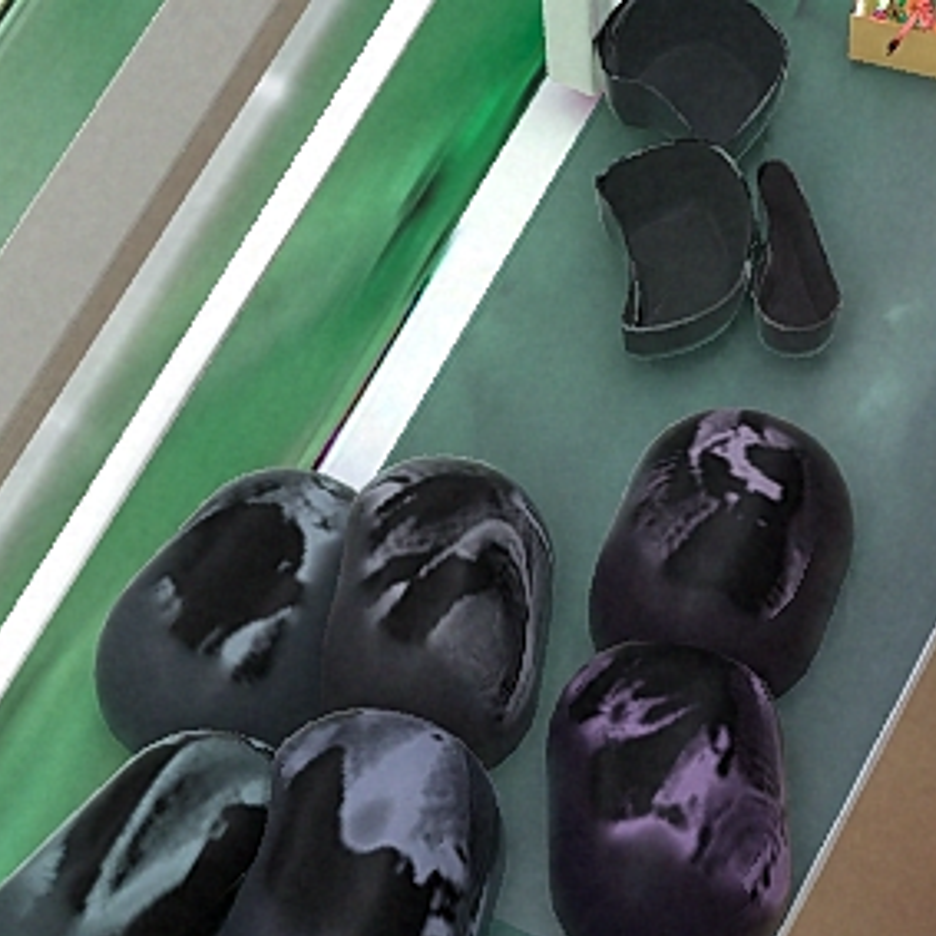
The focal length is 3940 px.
Input: How distant is the black domed cover at column 140, row 868 from the black open housing at column 709, row 229? Roughly is fine.
Output: 2 feet
Input: What distance separates the black open housing at column 709, row 229 from the camera? Roughly is fine.
Output: 9 feet
Input: distance from camera to the black domed cover at column 140, row 868? Roughly is fine.
Output: 8 feet
